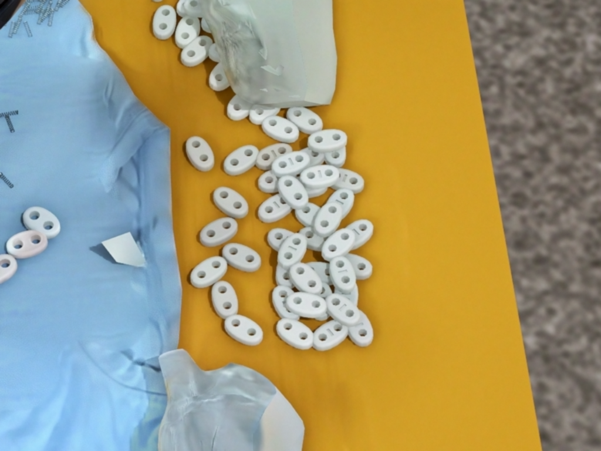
<question>i need the depth for the spot at pixel (219, 64)
(A) 0.9 m
(B) 1.3 m</question>
<answer>(B)</answer>
<question>i need the depth for the spot at pixel (97, 355)
(A) 1.2 m
(B) 0.7 m
(C) 2.0 m</question>
<answer>(A)</answer>
<question>i need the depth for the spot at pixel (126, 329)
(A) 5.4 m
(B) 1.2 m
(C) 2.5 m
(D) 0.6 m</question>
<answer>(B)</answer>
<question>i need the depth for the spot at pixel (162, 196)
(A) 1.2 m
(B) 2.6 m
(C) 5.7 m</question>
<answer>(A)</answer>
<question>i need the depth for the spot at pixel (143, 320)
(A) 2.6 m
(B) 1.2 m
(C) 0.6 m
(D) 5.6 m</question>
<answer>(B)</answer>
<question>i need the depth for the spot at pixel (283, 234)
(A) 1.2 m
(B) 2.4 m</question>
<answer>(A)</answer>
<question>What is the depth value of the spot at pixel (232, 63)?
(A) 0.3 m
(B) 0.1 m
(C) 1.3 m
(D) 0.6 m</question>
<answer>(C)</answer>
